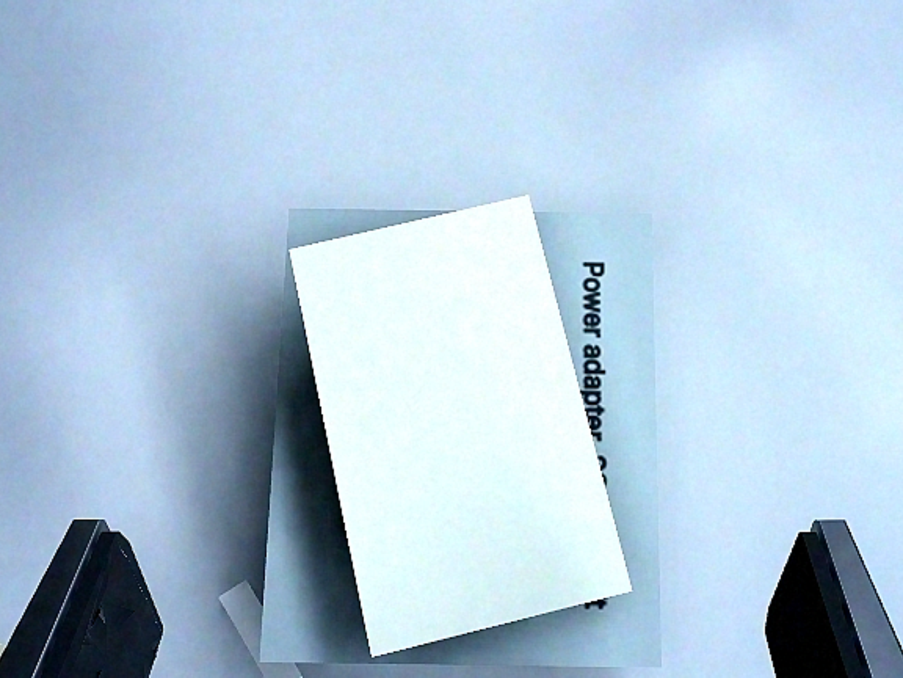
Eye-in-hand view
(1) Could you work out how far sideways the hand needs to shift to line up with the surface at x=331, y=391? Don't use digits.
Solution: Left: twenty-seven millimetres
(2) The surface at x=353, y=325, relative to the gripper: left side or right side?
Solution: Left
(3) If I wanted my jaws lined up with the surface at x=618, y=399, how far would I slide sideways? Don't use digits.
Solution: Right: thirty-one millimetres
